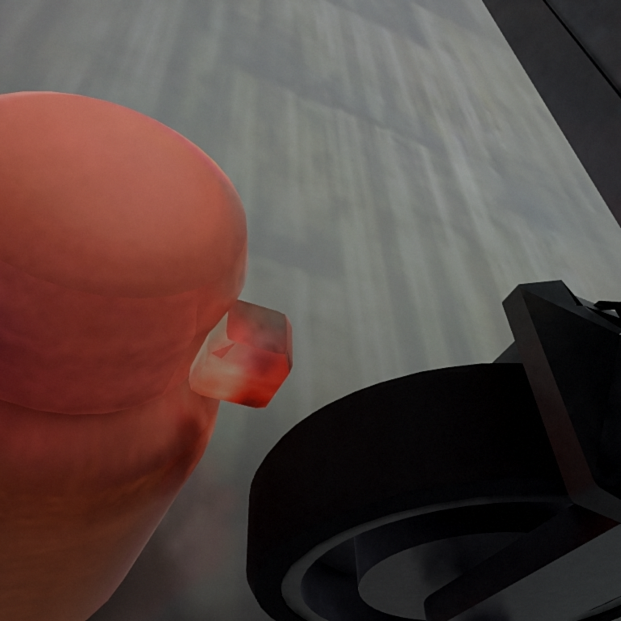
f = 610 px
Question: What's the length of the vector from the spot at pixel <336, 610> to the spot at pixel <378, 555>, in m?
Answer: I'd say 0.072 m.

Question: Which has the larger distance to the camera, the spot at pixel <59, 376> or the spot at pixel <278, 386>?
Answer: I'd go with the spot at pixel <278, 386>.

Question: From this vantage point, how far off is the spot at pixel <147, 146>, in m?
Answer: I'd estimate 0.165 m.

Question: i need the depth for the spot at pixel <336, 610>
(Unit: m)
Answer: Its depth is about 0.288 m.

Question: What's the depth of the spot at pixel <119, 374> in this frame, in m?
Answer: That's 0.149 m.

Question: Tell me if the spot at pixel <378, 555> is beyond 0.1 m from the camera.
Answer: yes

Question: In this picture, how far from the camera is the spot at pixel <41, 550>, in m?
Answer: Its depth is about 0.180 m.

